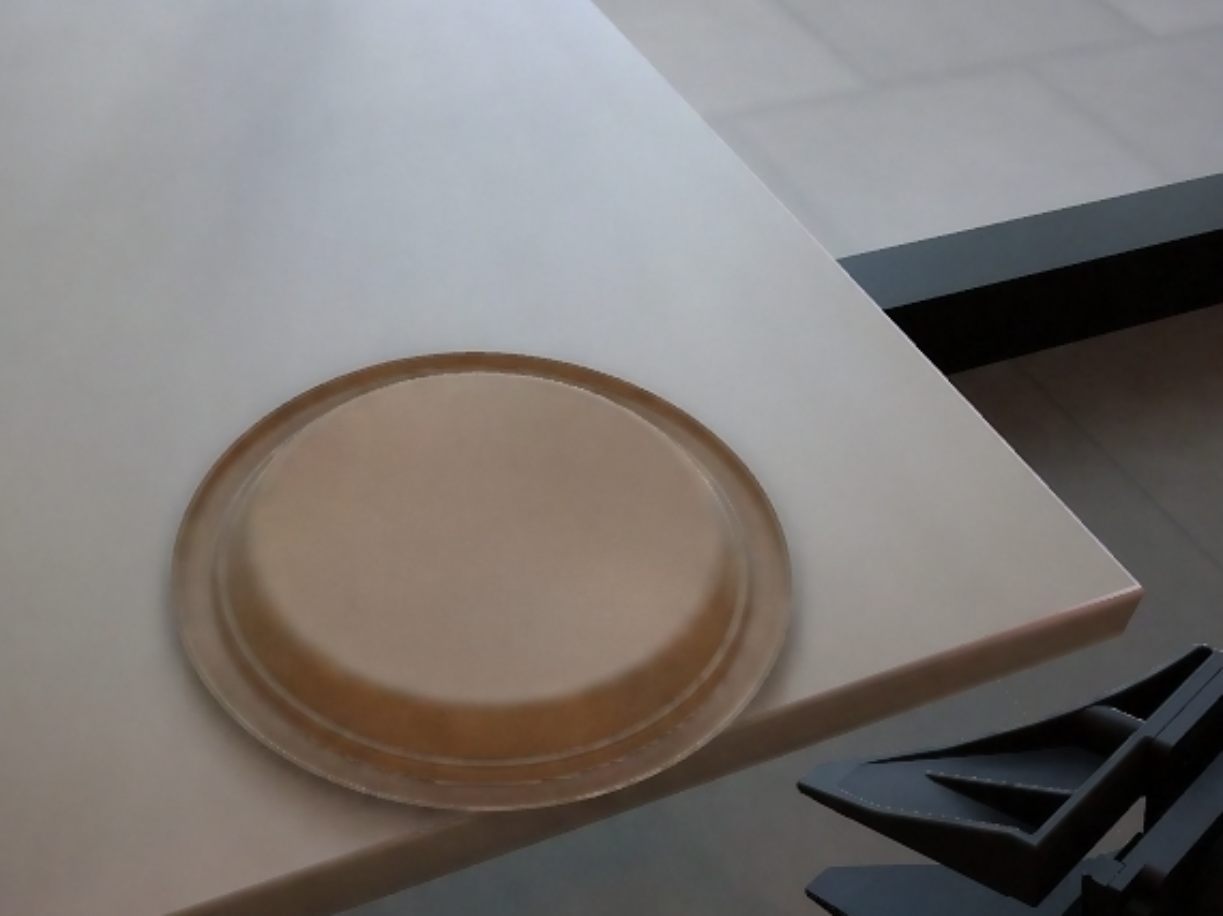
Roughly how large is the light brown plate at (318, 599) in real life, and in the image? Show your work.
True span ≈ 22.9 cm
Opposite edges: (172, 581), (791, 581)
Span in pixels = 791 - 172 = 619 px
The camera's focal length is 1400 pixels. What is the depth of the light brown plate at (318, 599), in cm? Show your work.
Depth = focal length · true span / span in pixels = 1400 · 22.9 / 619 = 51.8 cm
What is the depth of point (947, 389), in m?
0.615
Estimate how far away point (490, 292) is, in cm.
64.6
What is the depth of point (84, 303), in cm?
62.3
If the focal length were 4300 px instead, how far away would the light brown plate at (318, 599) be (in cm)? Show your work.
Depth = focal length · true span / span in pixels = 4300 · 22.9 / 619 = 159.1 cm
